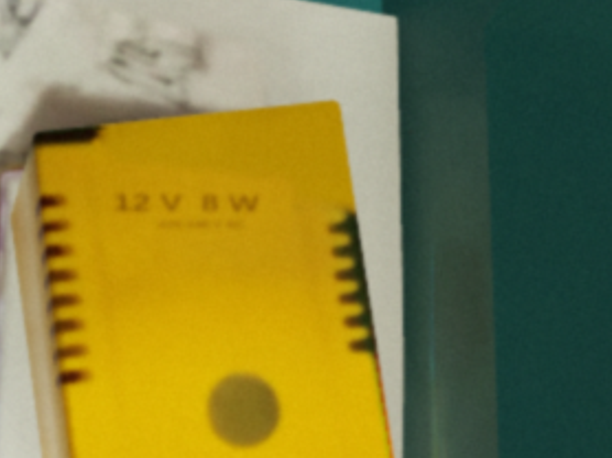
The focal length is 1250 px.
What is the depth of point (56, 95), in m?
0.272
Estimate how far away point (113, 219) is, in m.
0.221
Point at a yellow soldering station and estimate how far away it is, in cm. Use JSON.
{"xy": [137, 258], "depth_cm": 22.0}
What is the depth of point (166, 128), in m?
0.226
